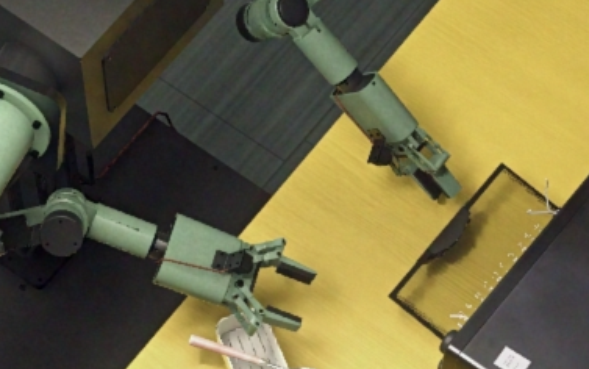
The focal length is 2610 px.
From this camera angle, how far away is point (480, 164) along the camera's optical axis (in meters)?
3.671

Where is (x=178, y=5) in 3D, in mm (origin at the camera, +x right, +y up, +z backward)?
(-143, 221, -3225)

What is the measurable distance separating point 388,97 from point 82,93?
52.6 cm

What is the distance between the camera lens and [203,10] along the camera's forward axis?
330.6cm

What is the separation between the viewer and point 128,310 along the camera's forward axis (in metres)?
3.993

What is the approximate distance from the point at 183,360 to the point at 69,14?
2.054 ft

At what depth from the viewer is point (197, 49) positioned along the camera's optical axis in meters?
4.632

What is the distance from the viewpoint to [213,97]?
15.044ft

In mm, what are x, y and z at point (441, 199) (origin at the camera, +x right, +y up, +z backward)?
(205, -21, -3645)

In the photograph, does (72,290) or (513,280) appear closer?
(513,280)

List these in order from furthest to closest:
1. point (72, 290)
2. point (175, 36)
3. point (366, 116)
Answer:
point (72, 290) > point (366, 116) > point (175, 36)

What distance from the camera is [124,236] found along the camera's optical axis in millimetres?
3376

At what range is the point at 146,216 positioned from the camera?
4069 millimetres

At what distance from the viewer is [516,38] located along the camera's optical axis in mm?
3768

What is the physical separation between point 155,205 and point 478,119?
0.619 metres

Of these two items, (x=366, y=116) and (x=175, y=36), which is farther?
(x=366, y=116)

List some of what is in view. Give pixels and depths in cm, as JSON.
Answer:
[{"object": "black toaster oven", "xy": [563, 326], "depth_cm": 333.6}]

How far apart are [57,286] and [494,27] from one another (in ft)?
2.604
